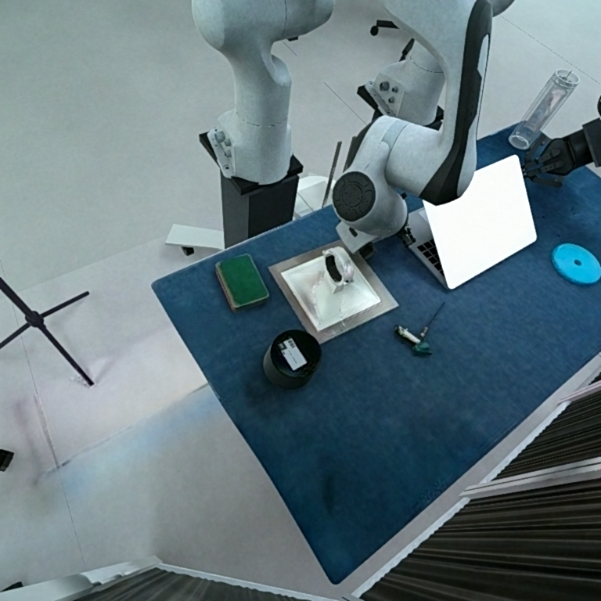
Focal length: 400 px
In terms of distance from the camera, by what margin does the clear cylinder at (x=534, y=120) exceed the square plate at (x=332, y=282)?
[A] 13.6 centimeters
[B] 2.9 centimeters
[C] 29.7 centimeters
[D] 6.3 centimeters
[C] 29.7 centimeters

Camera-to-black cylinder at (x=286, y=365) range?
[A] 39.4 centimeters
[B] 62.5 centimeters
[B] 62.5 centimeters

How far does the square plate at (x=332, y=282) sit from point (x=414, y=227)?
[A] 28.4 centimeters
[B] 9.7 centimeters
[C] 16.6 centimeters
[A] 28.4 centimeters

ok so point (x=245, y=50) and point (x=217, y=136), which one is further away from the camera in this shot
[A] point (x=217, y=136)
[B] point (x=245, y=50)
[A] point (x=217, y=136)

